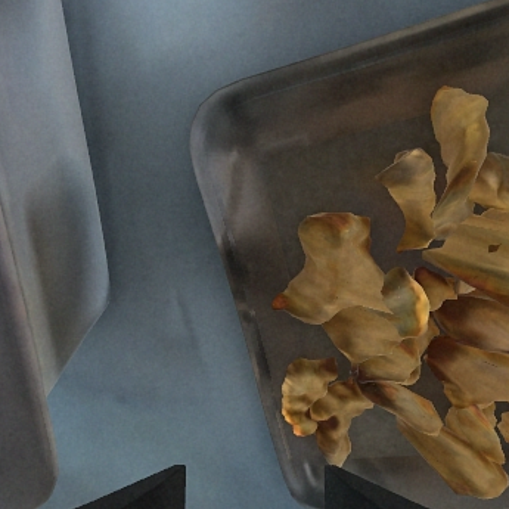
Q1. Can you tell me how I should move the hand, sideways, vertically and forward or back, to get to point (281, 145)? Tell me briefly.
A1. The move is 12mm right, 118mm up and 54mm forward.

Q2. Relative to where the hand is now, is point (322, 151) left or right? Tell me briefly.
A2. From what I can see, right.

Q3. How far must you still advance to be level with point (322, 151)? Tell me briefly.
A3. 57mm.

